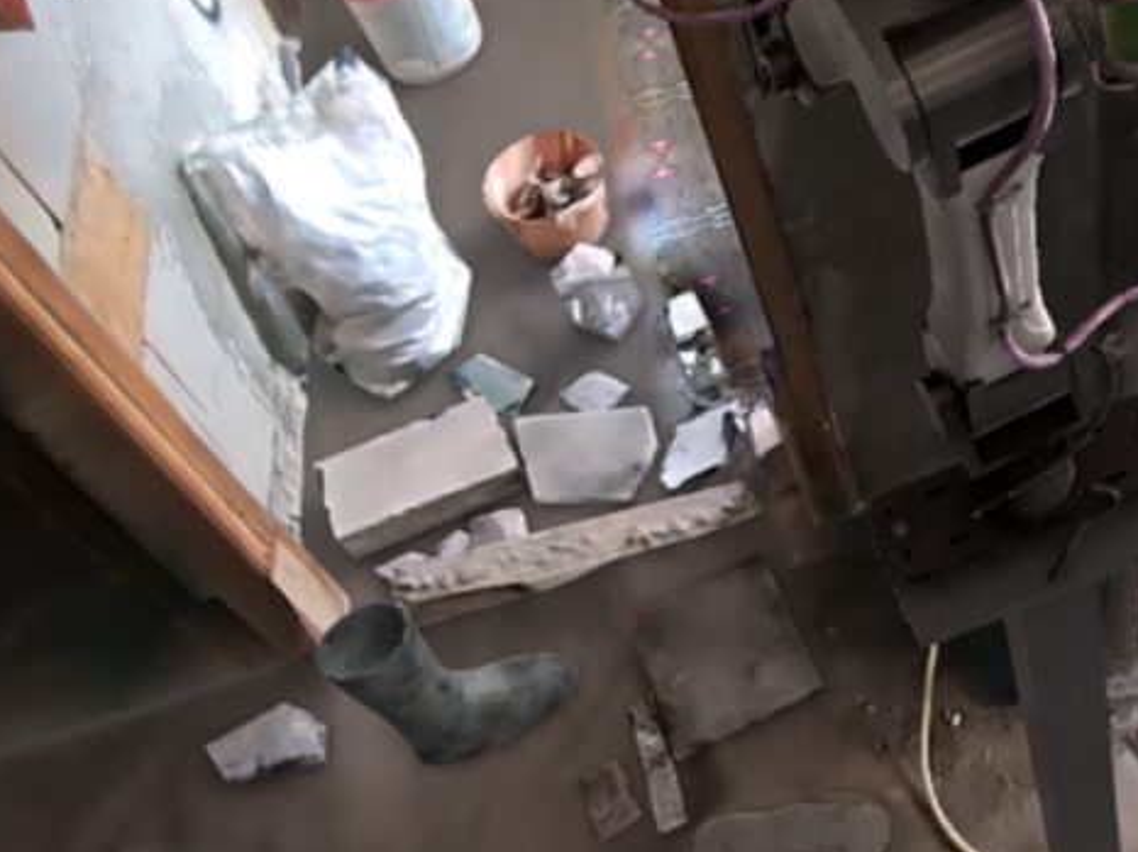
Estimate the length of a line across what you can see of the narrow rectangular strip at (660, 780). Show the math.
True span ≈ 19.7 cm
Edges: (639, 703), (674, 827)
Span in the image = √((674 − 639)² + (827 − 703)²) = 129 px
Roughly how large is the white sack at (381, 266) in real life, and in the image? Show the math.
True span ≈ 50.1 cm
Edges: (278, 110), (441, 357)
Span in the image = √((441 − 278)² + (357 − 110)²) = 296 px
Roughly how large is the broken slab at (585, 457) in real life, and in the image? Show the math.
True span ≈ 22.6 cm
Edges: (525, 463), (659, 451)
Span in the image = √((659 − 525)² + (463 − 451)²) = 135 px
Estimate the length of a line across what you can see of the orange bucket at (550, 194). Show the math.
True span ≈ 20.8 cm
Edges: (496, 217), (602, 173)
Span in the image = √((602 − 496)² + (217 − 173)²) = 115 px
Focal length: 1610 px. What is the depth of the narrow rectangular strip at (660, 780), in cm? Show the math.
Distance from the camera = focal length × true span / span in the image = 1610 × 19.7 / 129 = 245.9 cm
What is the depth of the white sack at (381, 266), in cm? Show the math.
Distance from the camera = focal length × true span / span in the image = 1610 × 50.1 / 296 = 272.5 cm
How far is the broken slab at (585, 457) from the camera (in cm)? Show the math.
Distance from the camera = focal length × true span / span in the image = 1610 × 22.6 / 135 = 269.5 cm
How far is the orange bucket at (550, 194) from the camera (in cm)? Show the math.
Distance from the camera = focal length × true span / span in the image = 1610 × 20.8 / 115 = 291.2 cm
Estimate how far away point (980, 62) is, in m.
0.73
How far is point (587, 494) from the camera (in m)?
2.60
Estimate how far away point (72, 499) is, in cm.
214.2
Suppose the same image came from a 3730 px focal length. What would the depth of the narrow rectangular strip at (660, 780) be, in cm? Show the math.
Distance from the camera = focal length × true span / span in the image = 3730 × 19.7 / 129 = 569.6 cm
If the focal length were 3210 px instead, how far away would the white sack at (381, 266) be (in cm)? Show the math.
Distance from the camera = focal length × true span / span in the image = 3210 × 50.1 / 296 = 543.3 cm
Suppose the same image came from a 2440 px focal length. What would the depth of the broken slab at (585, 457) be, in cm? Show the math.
Distance from the camera = focal length × true span / span in the image = 2440 × 22.6 / 135 = 408.5 cm
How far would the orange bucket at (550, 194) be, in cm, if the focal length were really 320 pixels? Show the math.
Distance from the camera = focal length × true span / span in the image = 320 × 20.8 / 115 = 57.9 cm
